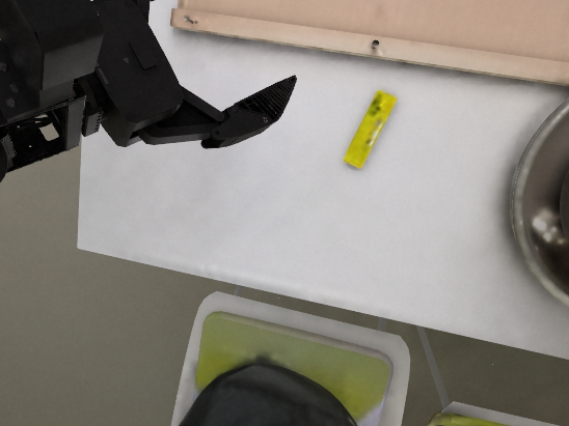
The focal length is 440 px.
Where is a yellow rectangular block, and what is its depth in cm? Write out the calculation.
Location: (358, 155)
Edge pixels: (351, 164), (388, 93)
Apparent size = √((388 - 351)² + (164 - 93)²) = 80 px
Actual size ≈ 8.7 cm
Depth = focal length × actual size / apparent size = 440 × 8.7 / 80 = 47.8 cm
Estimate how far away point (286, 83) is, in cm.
35.5
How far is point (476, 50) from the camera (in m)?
0.455
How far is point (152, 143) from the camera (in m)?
0.322
